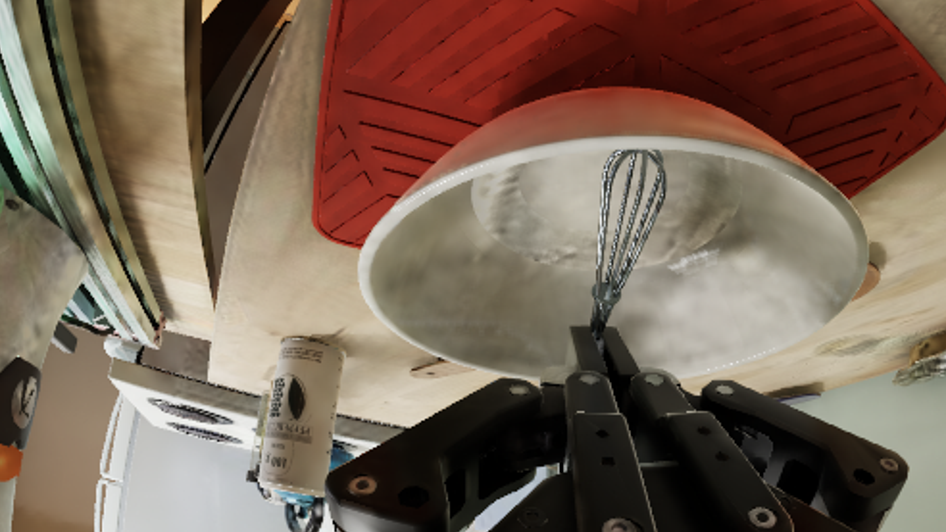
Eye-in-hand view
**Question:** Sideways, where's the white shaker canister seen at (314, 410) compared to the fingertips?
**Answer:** left by 0.162 meters

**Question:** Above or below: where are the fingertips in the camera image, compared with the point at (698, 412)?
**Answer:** above

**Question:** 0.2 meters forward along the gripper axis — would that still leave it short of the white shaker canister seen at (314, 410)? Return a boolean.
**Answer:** false

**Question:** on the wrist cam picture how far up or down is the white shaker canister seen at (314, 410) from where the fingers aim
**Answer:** down by 0.104 meters

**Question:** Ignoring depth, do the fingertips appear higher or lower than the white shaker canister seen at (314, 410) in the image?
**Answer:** higher

